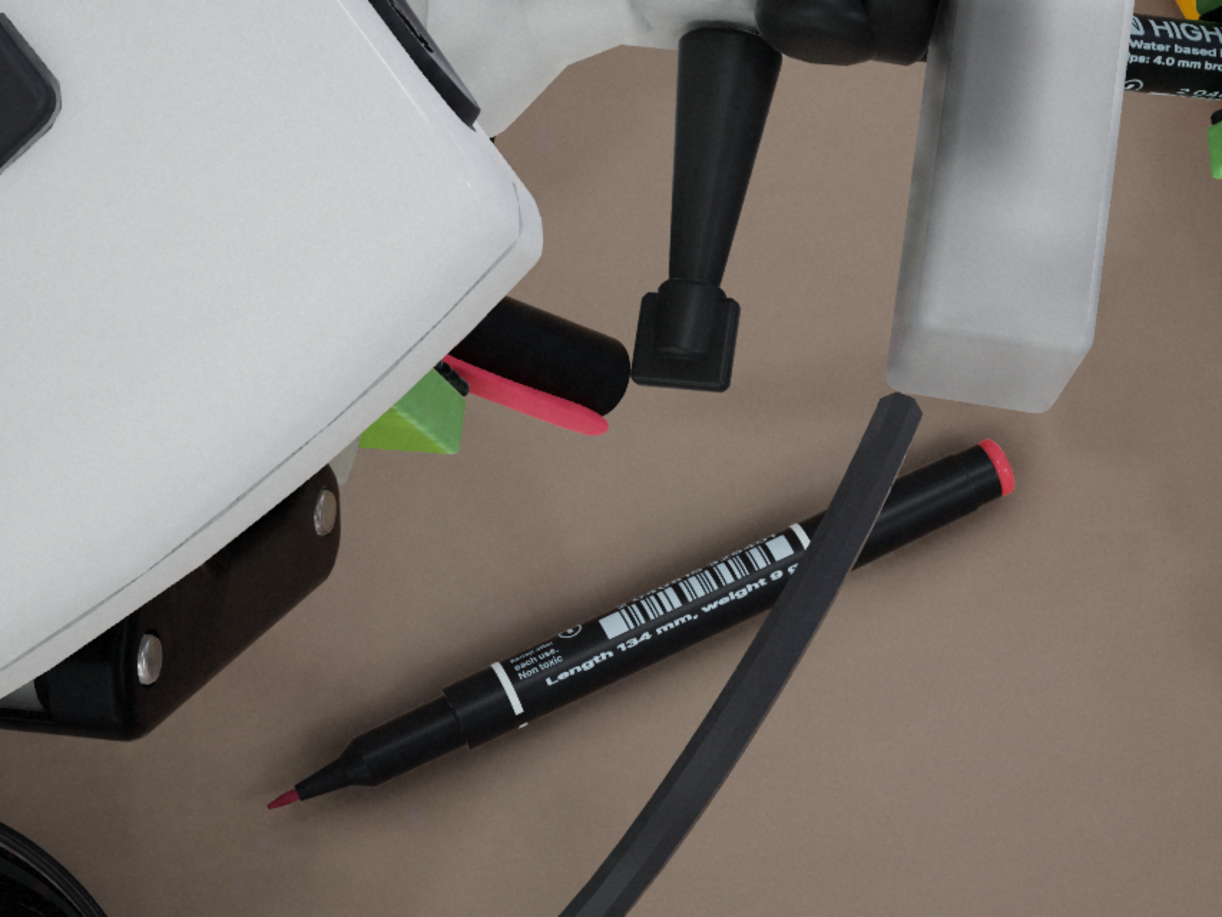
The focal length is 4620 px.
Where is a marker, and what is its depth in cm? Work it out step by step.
Location: (429, 725)
Endpoints: (539, 642), (568, 704)
Size in the image = √((568 - 539)² + (704 - 642)²) = 68 px
Real size ≈ 1.1 cm
Distance from the camera = focal length × real size / size in the image = 4620 × 1.1 / 68 = 74.7 cm
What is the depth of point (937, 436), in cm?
72.5
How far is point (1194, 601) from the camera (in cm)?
72.3
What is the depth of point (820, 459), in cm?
72.3
